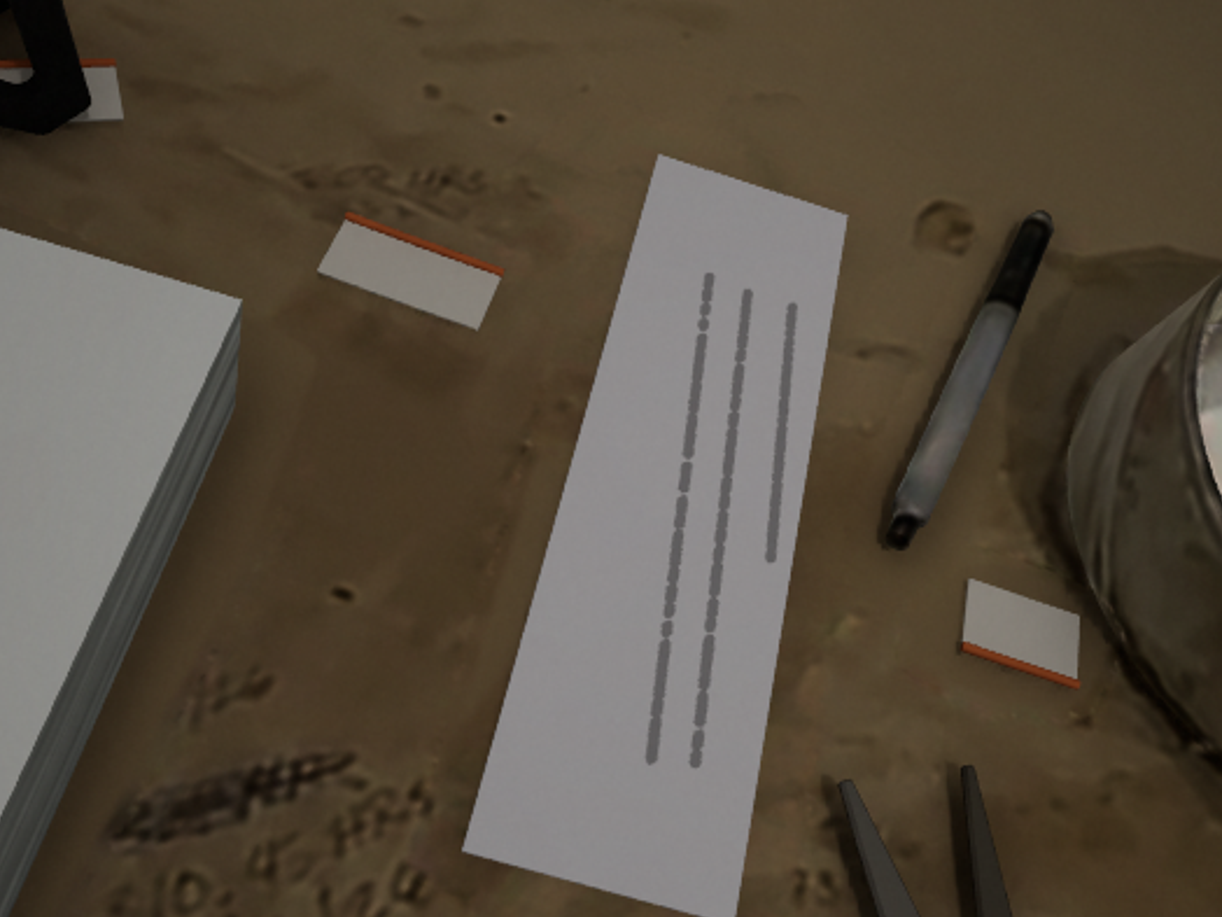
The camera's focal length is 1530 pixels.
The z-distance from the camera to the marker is 37.9 centimetres.
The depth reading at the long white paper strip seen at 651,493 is 34.4 centimetres.
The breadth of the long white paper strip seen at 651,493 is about 5.4 centimetres.
